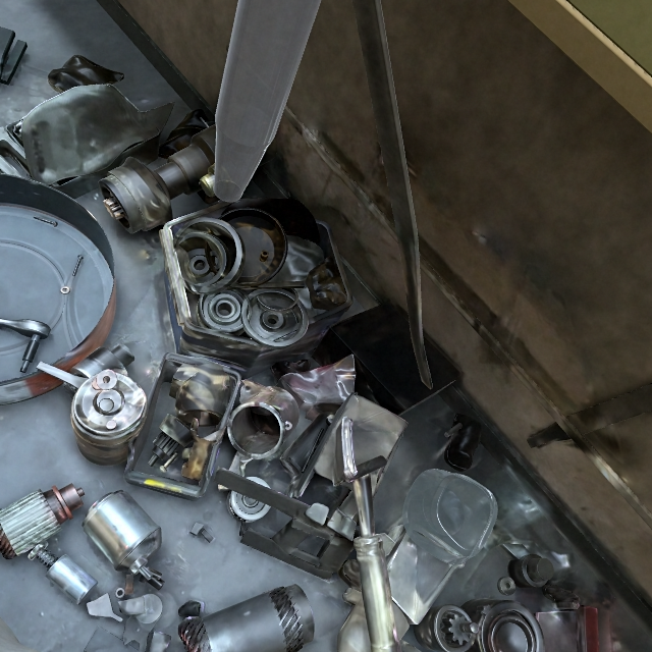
Operator: Between the round metal housing near <109, 412> and the steel ratchet near <43, 330>, how much farther out is the latter? Reply in plain English.
Robot: About 11.1 cm further away.
Operator: How far is the round metal housing near <109, 412> away from the metal bracket near <295, 529>? Reply in plain English.
Robot: ~26.3 cm
Operator: I'm checking: the metal bracket near <295, 529> further than 100 cm from the camera? Answer yes or no.
Robot: No.
Operator: Give me the range from the camera to pixel <121, 439>. Reply in plain English.
Robot: That's 62.1 cm.
Operator: Pixel <185, 97> is how far from the camera? Reply in plain English.
Robot: About 101.0 cm from the camera.
